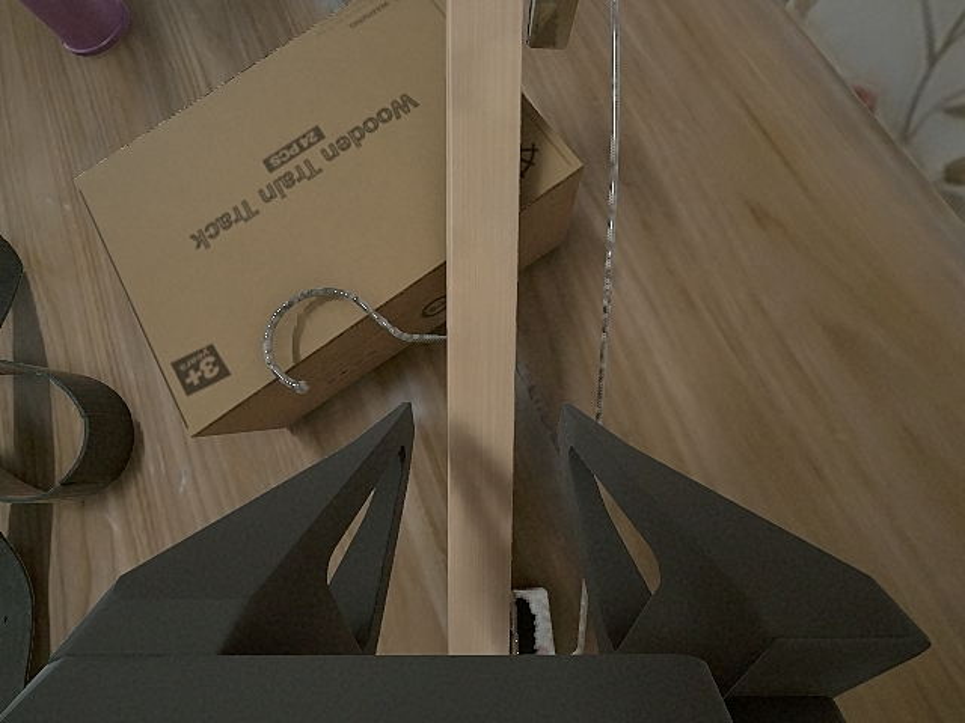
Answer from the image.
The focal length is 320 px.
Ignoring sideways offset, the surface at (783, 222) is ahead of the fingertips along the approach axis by 11.6 cm.
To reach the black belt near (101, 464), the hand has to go left.
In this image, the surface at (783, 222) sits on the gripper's right.
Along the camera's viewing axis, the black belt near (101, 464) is 19.3 cm out.
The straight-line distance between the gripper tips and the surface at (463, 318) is 3.9 cm.
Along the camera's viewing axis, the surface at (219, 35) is 25.7 cm out.
